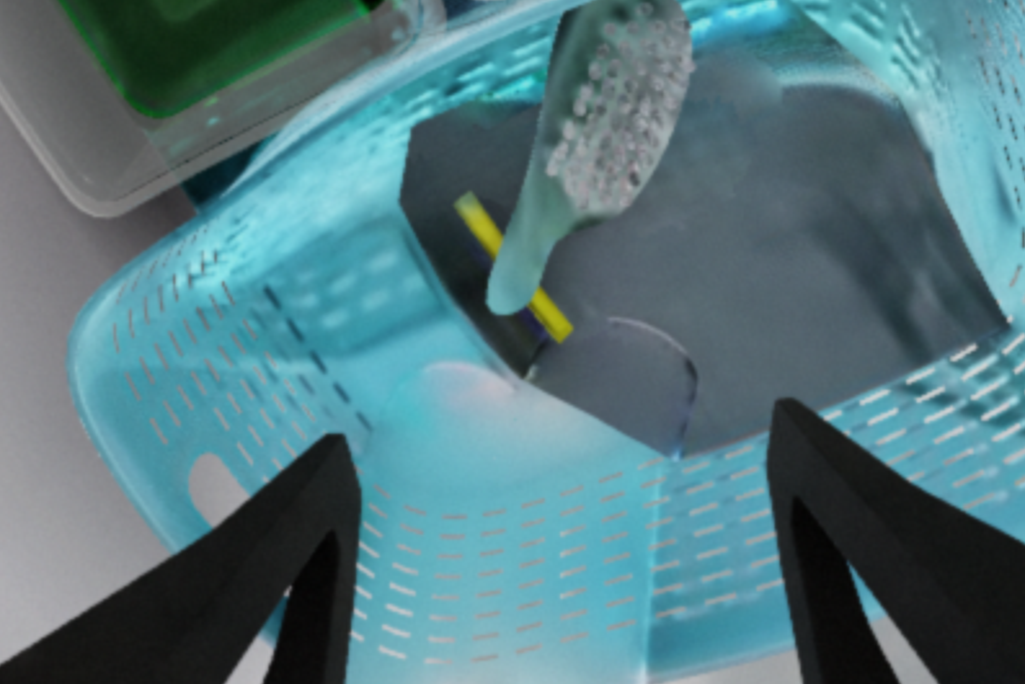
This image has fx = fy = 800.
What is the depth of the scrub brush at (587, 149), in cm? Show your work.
Real size ≈ 3.4 cm
Edges: (537, 136), (655, 167)
Apparent size = √((655 - 537)² + (167 - 136)²) = 122 px
Distance from the camera = focal length × real size / apparent size = 800 × 3.4 / 122 = 22.3 cm
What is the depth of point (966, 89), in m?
0.22
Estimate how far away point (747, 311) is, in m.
0.25
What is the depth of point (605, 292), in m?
0.25
